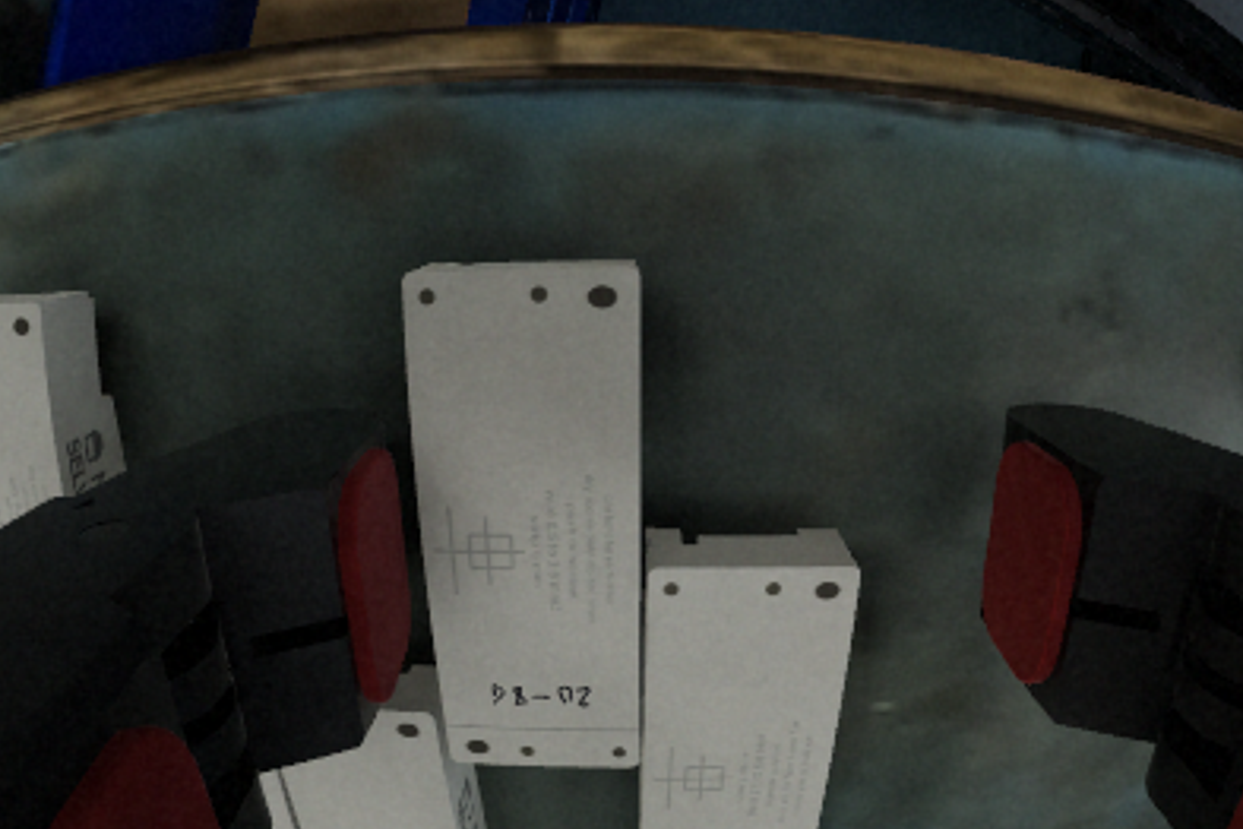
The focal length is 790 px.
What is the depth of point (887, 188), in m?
0.135
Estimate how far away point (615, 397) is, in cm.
12.1
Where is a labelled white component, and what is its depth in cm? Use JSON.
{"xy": [520, 634], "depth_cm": 13.2}
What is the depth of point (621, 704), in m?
0.136
